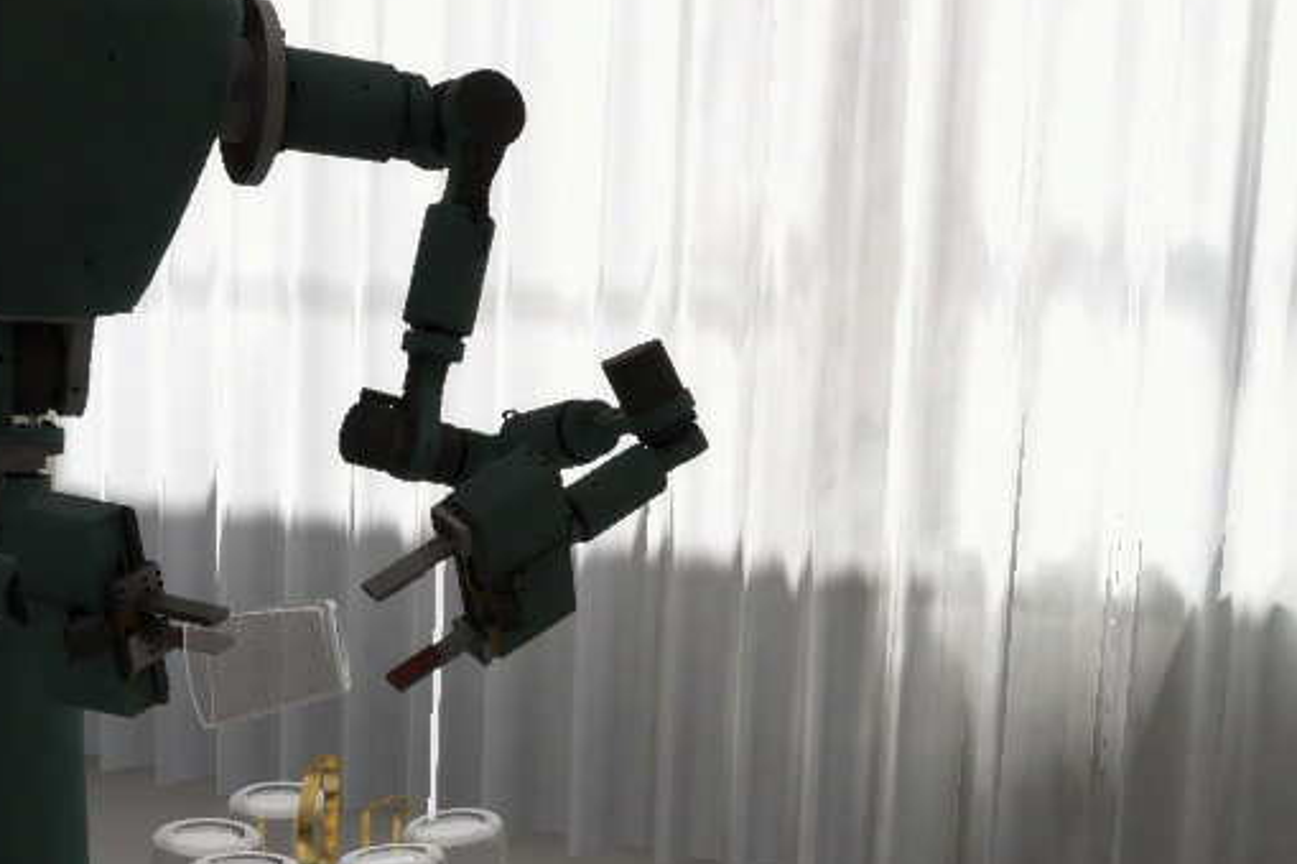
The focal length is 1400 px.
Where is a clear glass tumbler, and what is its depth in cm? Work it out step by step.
Pixel: (243, 653)
Edge pixels: (189, 678), (346, 641)
Size in pixels = sqrt((346 - 189)^2 + (678 - 641)^2) = 161 px
Physical size ≈ 11.4 cm
Depth = focal length * physical size / size in pixels = 1400 * 11.4 / 161 = 99.1 cm
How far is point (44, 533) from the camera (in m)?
0.952
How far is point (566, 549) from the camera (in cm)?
106.1
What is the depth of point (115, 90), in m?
1.127
